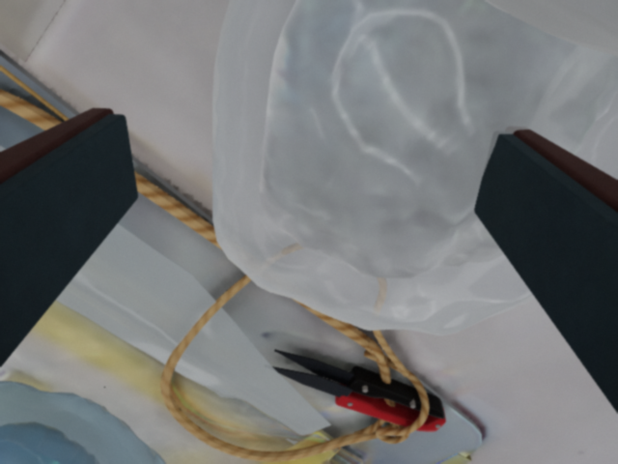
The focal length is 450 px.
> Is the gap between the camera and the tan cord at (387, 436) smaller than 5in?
no
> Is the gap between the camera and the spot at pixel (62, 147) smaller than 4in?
yes
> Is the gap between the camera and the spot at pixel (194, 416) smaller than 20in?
yes
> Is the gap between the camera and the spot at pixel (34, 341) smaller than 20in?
yes
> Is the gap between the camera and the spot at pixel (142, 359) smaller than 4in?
no
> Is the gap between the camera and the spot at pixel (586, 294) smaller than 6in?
yes
